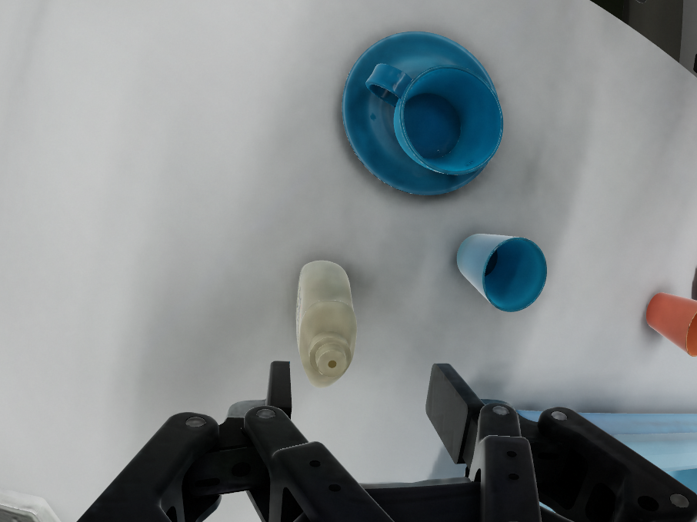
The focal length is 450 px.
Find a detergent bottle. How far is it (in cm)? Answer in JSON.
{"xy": [329, 327], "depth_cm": 20.5}
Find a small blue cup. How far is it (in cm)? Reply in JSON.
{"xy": [491, 272], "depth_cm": 27.2}
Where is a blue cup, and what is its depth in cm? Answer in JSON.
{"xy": [463, 111], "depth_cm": 24.0}
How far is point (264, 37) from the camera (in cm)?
24.3
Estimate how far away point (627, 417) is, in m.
0.290
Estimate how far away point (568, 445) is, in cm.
10.3
